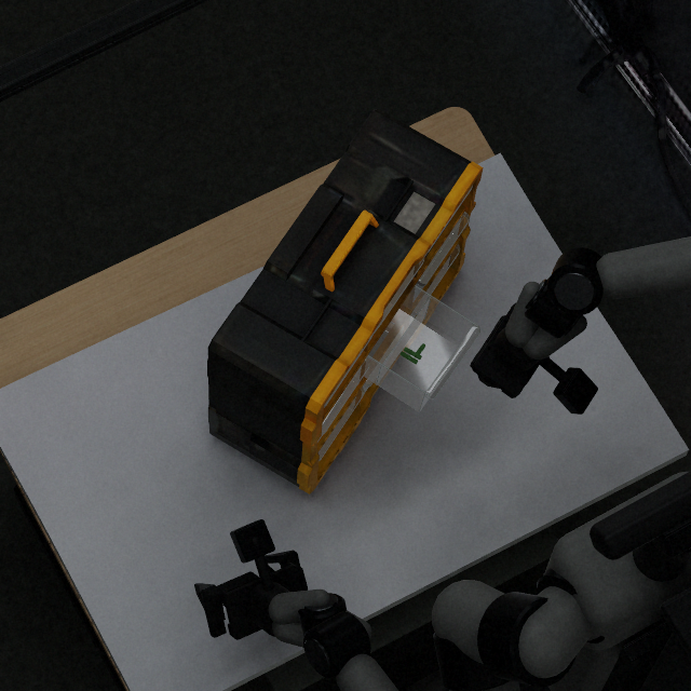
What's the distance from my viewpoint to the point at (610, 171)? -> 4.18 meters.
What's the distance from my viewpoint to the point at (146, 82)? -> 4.21 meters.
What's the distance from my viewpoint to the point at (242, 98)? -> 4.21 meters.
